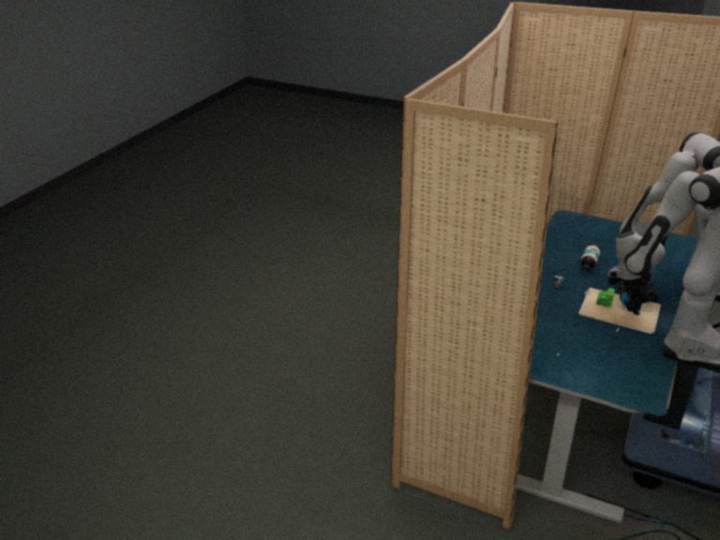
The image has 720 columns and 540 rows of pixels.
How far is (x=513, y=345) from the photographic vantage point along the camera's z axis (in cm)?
267.0

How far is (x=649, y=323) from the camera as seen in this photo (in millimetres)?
3024

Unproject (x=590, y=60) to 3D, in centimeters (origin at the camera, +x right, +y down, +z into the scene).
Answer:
(109.3, -99.5, 358.5)

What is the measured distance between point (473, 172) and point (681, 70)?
5.443ft

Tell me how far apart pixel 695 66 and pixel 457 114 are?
172.6 cm

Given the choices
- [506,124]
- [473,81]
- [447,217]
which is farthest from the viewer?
[473,81]

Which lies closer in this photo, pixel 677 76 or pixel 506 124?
pixel 506 124

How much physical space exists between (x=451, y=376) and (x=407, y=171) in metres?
0.830

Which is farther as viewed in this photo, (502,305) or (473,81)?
(473,81)

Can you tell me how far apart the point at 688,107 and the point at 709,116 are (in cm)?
10.5

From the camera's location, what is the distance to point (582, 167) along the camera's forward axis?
385.3 cm

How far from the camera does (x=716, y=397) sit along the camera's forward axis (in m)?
3.046

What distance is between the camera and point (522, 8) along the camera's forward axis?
3.555m

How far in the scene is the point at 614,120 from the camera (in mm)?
3682

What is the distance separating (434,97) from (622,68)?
4.631ft

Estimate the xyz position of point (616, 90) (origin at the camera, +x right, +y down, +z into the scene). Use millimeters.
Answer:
(1227, -859, 3609)

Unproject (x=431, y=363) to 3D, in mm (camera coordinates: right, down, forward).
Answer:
(272, 354, 2866)

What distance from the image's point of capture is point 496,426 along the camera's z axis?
9.424 ft

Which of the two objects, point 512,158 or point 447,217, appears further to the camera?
point 447,217

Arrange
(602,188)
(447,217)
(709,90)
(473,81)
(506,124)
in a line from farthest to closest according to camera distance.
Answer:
(602,188), (709,90), (473,81), (447,217), (506,124)

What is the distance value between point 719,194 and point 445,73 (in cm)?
100.3

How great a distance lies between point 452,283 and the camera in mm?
2655

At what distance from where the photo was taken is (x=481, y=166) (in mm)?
2403
